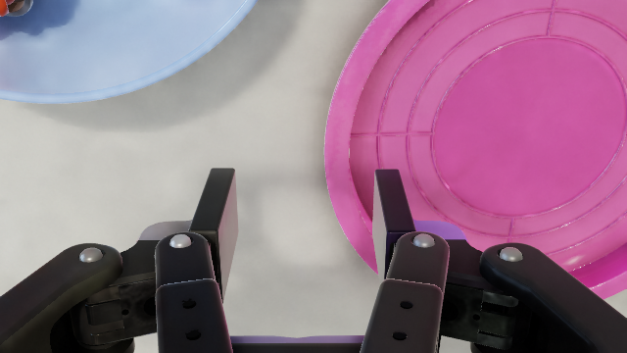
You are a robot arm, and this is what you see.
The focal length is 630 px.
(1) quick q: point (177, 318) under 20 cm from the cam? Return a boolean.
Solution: True
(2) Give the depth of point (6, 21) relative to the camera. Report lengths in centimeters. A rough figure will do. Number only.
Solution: 20
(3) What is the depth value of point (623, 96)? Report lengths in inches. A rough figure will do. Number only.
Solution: 10
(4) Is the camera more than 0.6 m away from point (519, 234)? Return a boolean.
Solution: False
